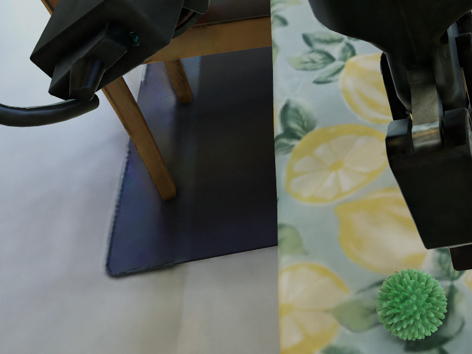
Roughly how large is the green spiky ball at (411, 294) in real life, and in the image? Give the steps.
Actual size ≈ 3.7 cm
Opposite edges: (411, 270), (411, 339)
Apparent size = 339 - 270 = 69 px
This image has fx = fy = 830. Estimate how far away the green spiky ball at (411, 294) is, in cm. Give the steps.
Depth = focal length · actual size / apparent size = 830 · 3.7 / 69 = 44.5 cm
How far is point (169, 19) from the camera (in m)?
0.241
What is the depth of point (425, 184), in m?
0.276
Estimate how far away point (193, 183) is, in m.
1.712
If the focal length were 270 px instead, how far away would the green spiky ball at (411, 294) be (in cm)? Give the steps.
Depth = focal length · actual size / apparent size = 270 · 3.7 / 69 = 14.5 cm
